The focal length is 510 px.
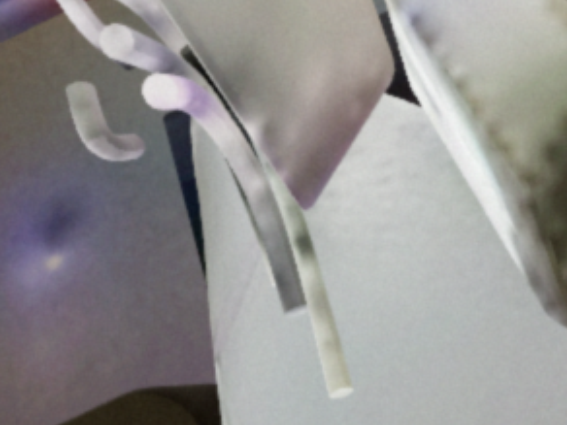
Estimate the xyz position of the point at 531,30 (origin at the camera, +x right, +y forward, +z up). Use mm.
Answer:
(65, 125, 48)

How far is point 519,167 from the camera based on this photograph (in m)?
0.101

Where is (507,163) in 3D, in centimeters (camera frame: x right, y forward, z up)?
(4.9, 10.4, 1.1)

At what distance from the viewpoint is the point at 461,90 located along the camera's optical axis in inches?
4.94

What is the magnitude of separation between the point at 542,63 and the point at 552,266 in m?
0.050

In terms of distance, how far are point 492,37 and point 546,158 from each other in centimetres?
4.9

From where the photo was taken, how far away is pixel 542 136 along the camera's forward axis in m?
0.102

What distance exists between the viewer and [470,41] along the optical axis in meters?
0.135

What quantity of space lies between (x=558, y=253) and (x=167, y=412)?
0.662 metres

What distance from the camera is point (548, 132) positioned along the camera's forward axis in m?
0.101

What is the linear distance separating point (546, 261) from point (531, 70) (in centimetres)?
4.6

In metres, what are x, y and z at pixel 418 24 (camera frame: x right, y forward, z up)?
(0.042, 0.154, 0.059)

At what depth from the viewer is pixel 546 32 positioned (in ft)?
0.397

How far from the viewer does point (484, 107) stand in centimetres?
11.6

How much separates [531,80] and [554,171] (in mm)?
28

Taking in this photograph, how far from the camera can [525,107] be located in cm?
10.9

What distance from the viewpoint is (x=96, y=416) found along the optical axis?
0.720 metres
